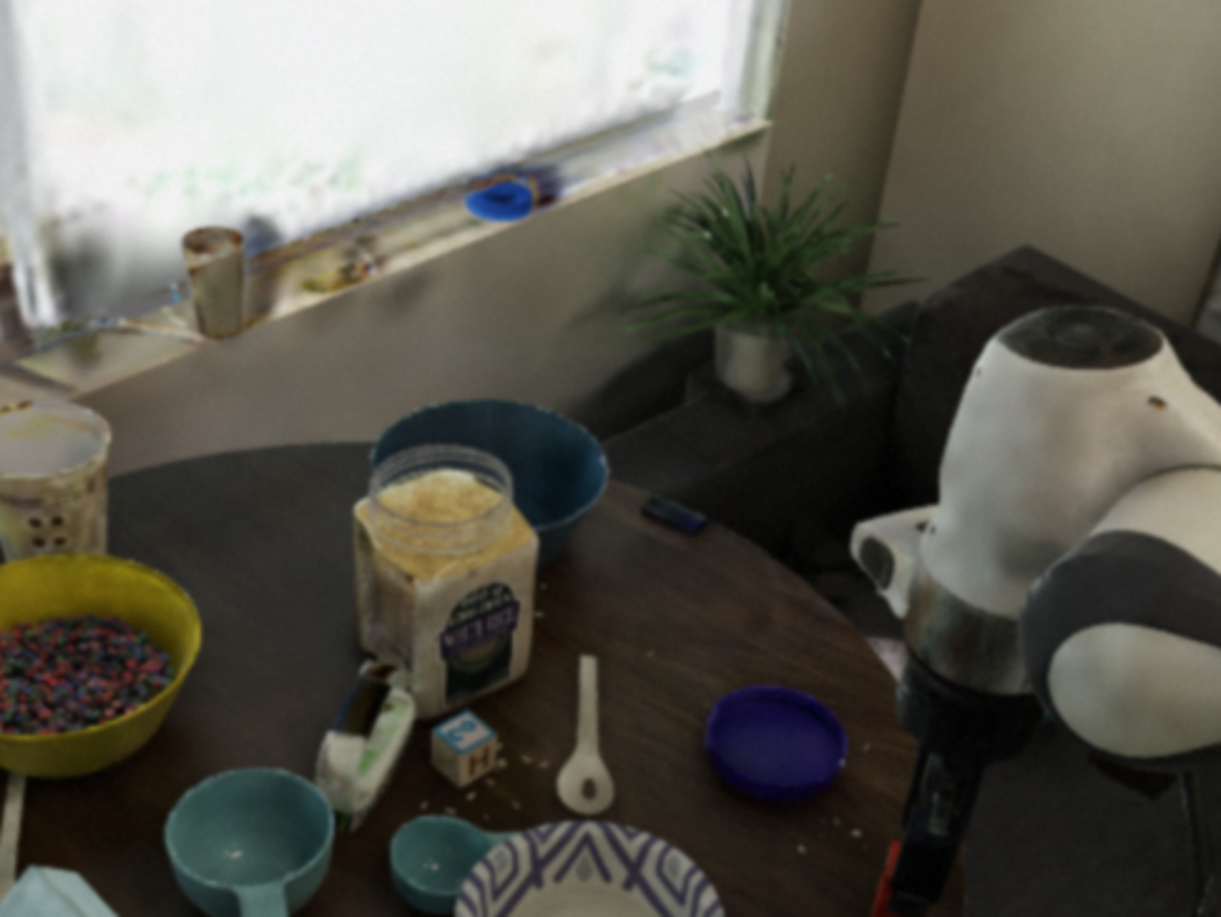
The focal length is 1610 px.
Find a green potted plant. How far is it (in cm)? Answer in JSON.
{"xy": [749, 285], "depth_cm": 210.2}
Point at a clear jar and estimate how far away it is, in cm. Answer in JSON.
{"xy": [473, 561], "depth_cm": 99.6}
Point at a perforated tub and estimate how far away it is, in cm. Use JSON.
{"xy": [51, 483], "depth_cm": 102.8}
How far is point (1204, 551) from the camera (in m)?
0.629
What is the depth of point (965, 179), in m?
2.588
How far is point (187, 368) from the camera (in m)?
1.766
